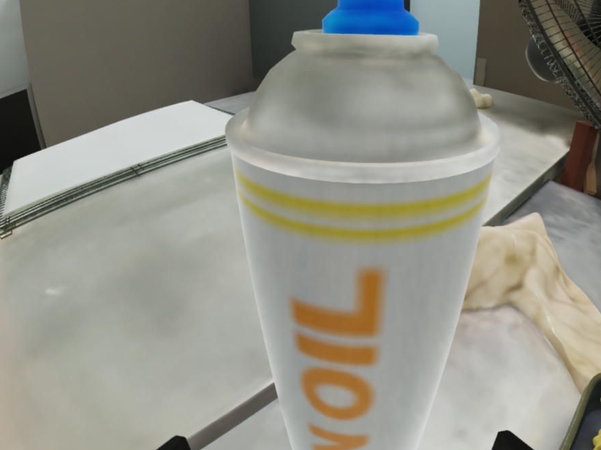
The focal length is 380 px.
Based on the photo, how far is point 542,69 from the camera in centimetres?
66.3

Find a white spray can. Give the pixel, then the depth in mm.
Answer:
[358,305], 78 mm

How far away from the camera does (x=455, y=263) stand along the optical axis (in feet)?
0.26

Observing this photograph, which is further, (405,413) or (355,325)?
(405,413)

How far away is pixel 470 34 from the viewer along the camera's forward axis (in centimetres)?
153.6

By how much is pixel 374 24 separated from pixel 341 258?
4.7 centimetres

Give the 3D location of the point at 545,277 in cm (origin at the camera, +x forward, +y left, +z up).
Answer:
(31.4, -23.7, -5.2)

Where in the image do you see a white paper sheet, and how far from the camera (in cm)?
[109,154], 73.0 cm

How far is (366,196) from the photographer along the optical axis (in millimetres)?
65

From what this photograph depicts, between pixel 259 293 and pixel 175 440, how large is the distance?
0.162ft

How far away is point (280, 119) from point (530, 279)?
33.7 centimetres

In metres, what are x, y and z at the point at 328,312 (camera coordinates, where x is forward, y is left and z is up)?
(0.082, -0.006, -0.019)

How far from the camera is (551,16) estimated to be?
1.668ft

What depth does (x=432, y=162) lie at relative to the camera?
6.2 centimetres

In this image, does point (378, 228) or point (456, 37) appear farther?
point (456, 37)

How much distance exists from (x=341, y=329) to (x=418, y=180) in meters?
0.04

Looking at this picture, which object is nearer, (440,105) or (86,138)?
(440,105)

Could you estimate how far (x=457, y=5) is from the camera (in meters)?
1.52

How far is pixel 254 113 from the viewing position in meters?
0.08
